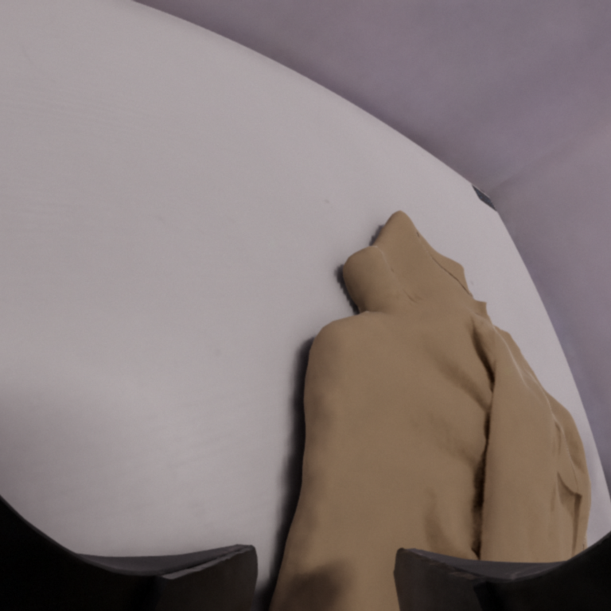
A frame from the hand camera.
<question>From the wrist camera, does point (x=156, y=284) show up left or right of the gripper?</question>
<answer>Left.</answer>
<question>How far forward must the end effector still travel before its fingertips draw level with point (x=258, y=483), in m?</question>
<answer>Roughly 0.031 m.</answer>
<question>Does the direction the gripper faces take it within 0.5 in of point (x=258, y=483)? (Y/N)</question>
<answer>N.</answer>
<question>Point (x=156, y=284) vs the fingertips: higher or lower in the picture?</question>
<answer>Higher.</answer>
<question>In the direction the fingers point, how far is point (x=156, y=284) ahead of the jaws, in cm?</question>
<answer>Roughly 5.3 cm.</answer>
